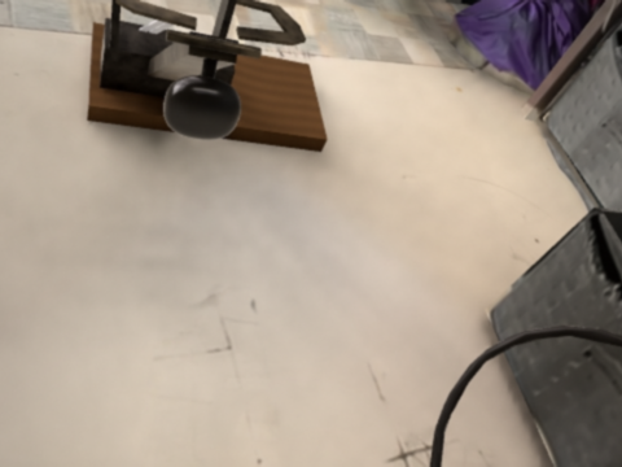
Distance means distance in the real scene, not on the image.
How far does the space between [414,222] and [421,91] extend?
27.2 cm

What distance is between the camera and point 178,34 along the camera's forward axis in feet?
1.416

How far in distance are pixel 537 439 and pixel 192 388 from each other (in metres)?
0.352

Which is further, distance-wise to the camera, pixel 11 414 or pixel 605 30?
pixel 605 30

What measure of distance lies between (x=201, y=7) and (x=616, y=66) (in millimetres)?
582

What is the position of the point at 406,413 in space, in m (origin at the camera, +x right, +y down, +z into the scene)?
(0.091, 0.172, 0.596)

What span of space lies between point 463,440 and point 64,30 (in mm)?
637

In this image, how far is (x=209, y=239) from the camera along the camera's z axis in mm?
641

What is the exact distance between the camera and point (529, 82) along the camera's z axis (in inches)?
40.34

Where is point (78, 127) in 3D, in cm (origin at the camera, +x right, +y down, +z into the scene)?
(-24.3, -11.1, 67.0)

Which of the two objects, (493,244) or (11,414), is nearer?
(11,414)

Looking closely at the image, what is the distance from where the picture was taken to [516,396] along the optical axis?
652mm

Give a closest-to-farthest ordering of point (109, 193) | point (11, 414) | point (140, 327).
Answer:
point (11, 414)
point (140, 327)
point (109, 193)

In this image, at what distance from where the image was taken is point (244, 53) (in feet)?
1.476

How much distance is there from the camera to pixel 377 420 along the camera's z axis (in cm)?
58.1

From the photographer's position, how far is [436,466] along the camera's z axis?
0.346 meters

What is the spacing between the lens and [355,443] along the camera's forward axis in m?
0.560

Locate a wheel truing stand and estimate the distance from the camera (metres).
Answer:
[158,60], 0.596 metres
